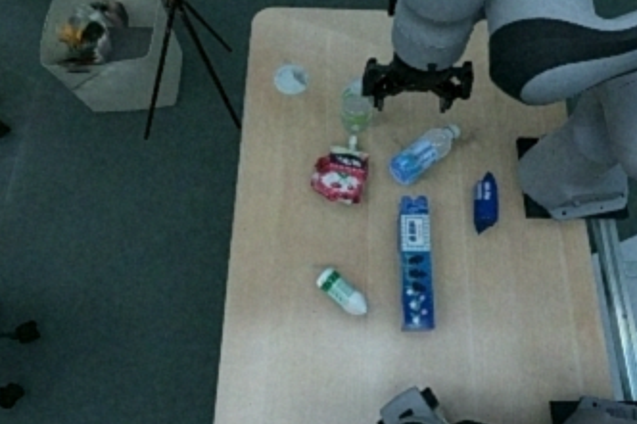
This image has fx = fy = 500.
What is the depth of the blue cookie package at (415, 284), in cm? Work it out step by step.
Actual size ≈ 23.6 cm
Edge pixels: (414, 199), (417, 331)
Size in the image = √((417 − 414)² + (331 − 199)²) = 132 px
Distance = focal length × actual size / size in the image = 500 × 23.6 / 132 = 89.4 cm
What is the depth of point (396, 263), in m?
0.954
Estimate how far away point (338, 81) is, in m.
1.100
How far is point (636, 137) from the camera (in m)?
0.659
